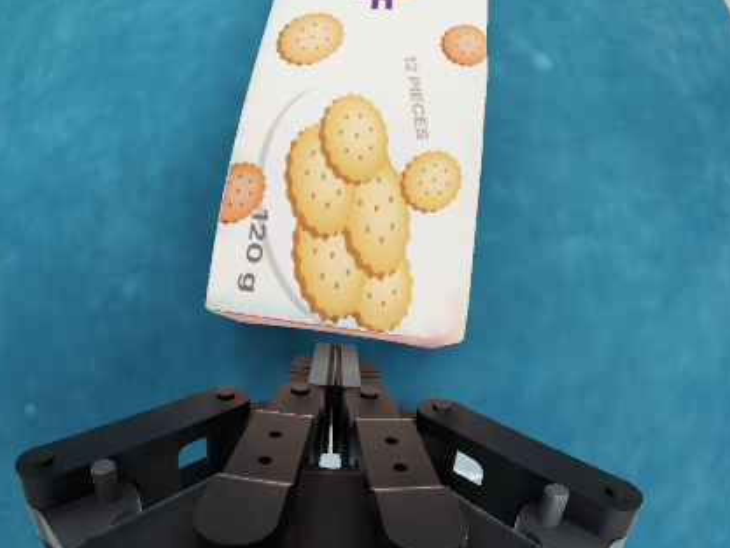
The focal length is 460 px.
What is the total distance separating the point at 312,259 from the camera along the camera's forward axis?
0.149 m

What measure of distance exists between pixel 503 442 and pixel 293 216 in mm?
96

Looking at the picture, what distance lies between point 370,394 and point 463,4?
6.28 inches

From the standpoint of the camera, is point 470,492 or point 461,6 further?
point 461,6

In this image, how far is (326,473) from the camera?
8.1 cm

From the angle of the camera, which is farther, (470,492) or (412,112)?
(412,112)

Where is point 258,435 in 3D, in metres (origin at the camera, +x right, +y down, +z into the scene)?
(-0.020, 0.030, 0.081)

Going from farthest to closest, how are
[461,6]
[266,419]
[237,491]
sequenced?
[461,6] > [266,419] > [237,491]

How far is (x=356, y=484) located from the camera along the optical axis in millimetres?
78

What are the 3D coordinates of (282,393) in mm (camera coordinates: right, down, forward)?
(-20, 30, 111)

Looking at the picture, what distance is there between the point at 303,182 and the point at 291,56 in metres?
0.052

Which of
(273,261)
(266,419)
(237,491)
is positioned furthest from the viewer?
(273,261)

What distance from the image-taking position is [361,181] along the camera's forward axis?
154 millimetres

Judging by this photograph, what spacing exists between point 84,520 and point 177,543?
0.024m

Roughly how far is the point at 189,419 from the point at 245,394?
0.018 meters

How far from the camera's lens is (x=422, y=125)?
6.23 inches

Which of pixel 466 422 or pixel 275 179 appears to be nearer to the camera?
pixel 466 422

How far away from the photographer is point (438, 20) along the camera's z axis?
6.54 inches

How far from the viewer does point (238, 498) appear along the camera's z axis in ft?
0.193

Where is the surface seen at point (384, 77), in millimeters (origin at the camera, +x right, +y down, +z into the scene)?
(8, -73, 160)

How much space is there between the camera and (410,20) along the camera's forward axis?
16.5cm

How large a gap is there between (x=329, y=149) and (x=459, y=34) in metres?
0.074

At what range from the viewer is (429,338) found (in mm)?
149
